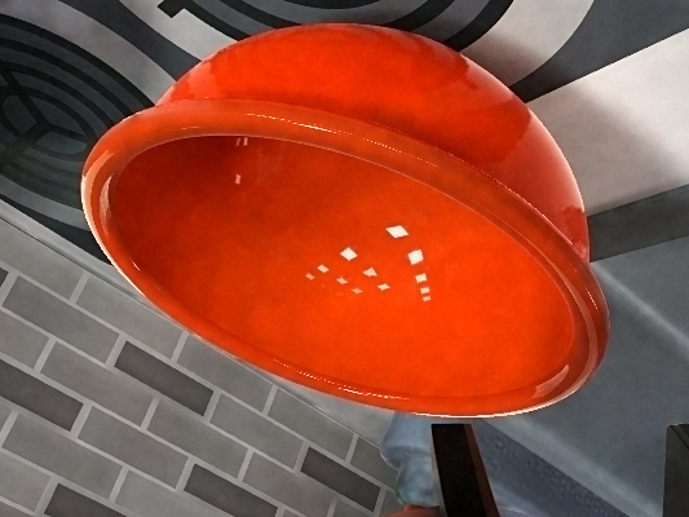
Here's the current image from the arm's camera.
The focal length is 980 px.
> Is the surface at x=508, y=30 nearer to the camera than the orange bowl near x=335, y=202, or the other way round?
the surface at x=508, y=30
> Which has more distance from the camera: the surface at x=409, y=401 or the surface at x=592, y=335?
the surface at x=409, y=401
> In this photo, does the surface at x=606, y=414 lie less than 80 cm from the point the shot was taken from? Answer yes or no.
yes
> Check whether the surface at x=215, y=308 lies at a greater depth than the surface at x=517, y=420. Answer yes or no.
no
